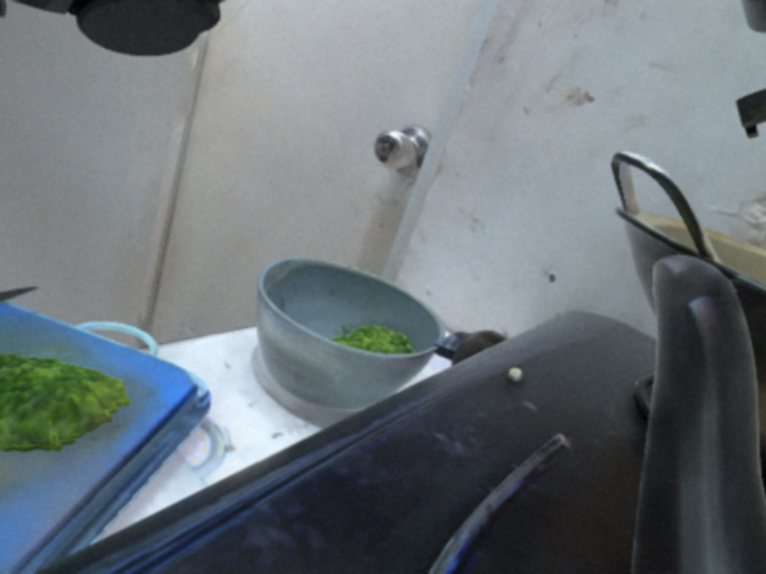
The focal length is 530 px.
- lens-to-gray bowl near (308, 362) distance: 15in.
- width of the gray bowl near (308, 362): 5in.
